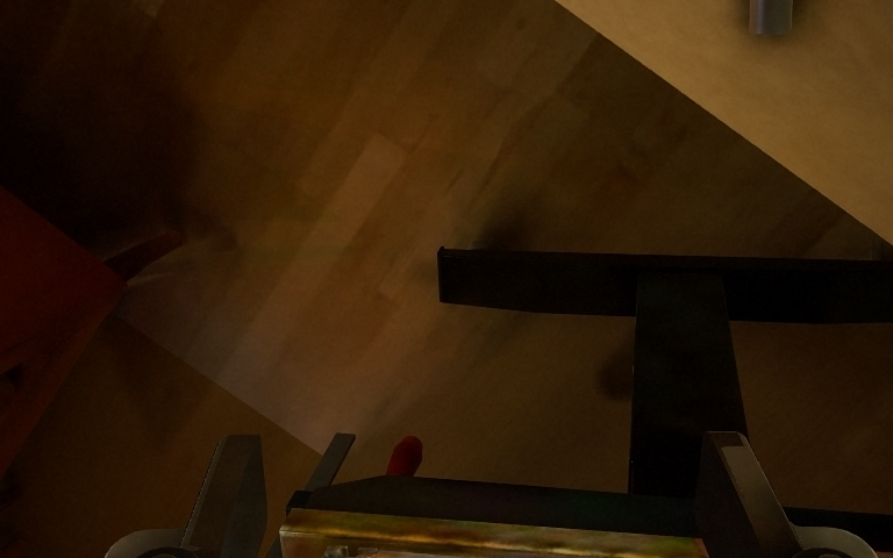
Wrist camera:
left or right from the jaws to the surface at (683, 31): right
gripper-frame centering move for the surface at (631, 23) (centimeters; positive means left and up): (-9, 3)
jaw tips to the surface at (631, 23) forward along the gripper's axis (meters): 0.37
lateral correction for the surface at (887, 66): right
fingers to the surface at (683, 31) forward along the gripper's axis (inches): 14
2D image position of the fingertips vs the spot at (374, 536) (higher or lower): higher
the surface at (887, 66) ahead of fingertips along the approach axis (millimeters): 344
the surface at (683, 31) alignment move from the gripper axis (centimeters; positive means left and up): (-12, 3)
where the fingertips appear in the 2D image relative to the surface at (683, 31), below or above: below
